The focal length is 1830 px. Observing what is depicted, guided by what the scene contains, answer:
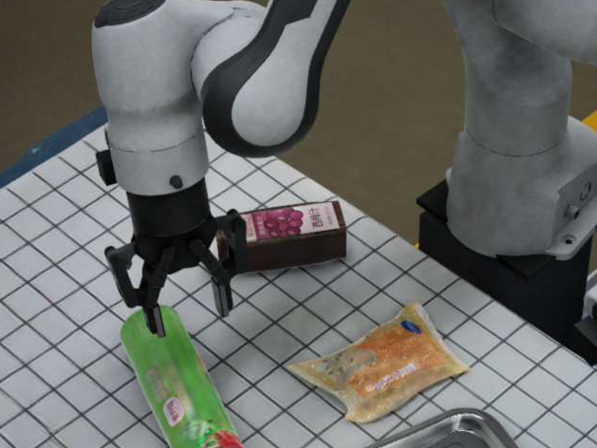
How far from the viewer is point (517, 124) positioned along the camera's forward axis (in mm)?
1901

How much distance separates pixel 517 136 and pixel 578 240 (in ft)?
0.581

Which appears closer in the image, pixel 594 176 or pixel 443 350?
pixel 443 350

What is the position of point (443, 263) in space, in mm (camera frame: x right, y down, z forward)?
(166, 45, 2089)

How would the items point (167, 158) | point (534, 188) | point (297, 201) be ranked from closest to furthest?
point (167, 158) → point (534, 188) → point (297, 201)

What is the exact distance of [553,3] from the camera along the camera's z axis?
175.6 cm

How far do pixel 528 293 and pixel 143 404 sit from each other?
461mm

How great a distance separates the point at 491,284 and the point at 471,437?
0.818ft

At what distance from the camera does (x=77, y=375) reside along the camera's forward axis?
1.913m

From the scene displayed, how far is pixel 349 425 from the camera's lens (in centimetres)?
185.8

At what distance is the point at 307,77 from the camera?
1.563 m

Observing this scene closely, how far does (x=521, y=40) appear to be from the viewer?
1.891 metres

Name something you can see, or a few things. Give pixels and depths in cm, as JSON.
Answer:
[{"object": "orange food packet", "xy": [396, 359], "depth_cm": 188.2}]

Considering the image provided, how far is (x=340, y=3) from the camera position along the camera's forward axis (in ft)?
5.087

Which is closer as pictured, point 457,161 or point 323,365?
point 323,365

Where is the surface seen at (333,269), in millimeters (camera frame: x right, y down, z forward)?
(39, 50, 2015)

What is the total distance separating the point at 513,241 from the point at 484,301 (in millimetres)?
79

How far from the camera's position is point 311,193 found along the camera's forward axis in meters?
2.101
